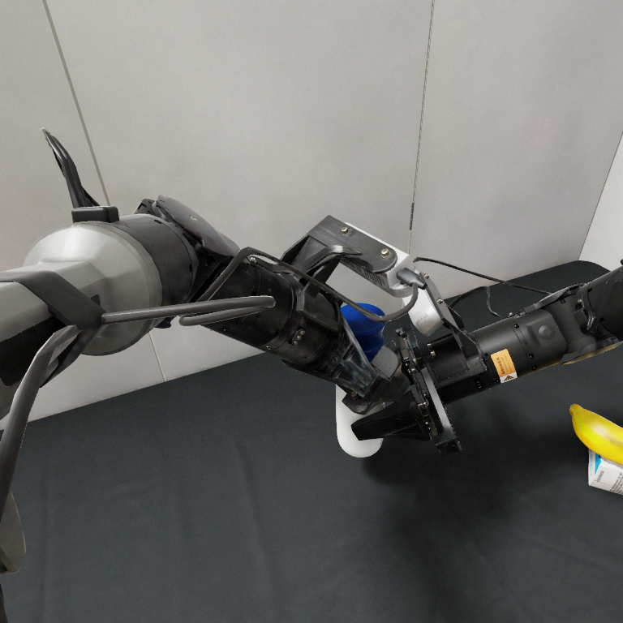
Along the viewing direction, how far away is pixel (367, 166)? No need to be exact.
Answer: 0.62 m.
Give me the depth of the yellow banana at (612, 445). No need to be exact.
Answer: 0.49 m.
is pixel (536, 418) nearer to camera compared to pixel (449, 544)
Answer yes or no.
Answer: No.
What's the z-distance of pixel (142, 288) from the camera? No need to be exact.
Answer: 0.19 m.
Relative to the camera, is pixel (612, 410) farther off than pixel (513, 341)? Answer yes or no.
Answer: Yes.
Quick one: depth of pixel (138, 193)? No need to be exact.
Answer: 0.53 m.
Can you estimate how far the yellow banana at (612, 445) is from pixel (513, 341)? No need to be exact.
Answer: 0.18 m.
